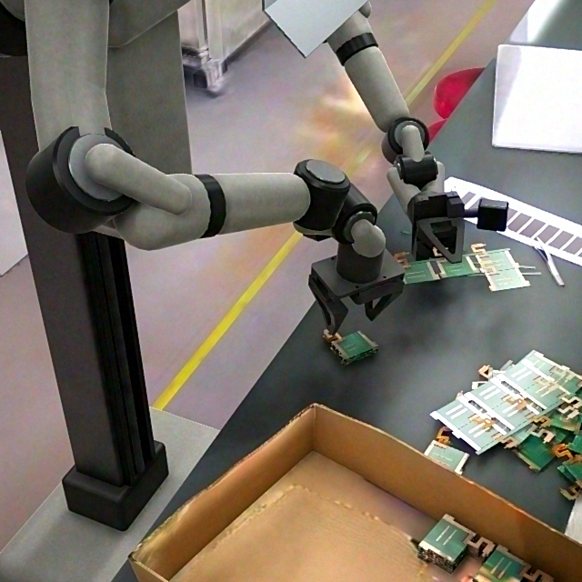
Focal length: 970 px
| camera-nearest of the green circuit board at <470, 429> and the tweezers at <550, 262> | The green circuit board |
| the surface at <35, 272> distance from lens | 146cm |
| dist the surface at <438, 97> to the surface at <85, 137> | 183cm |
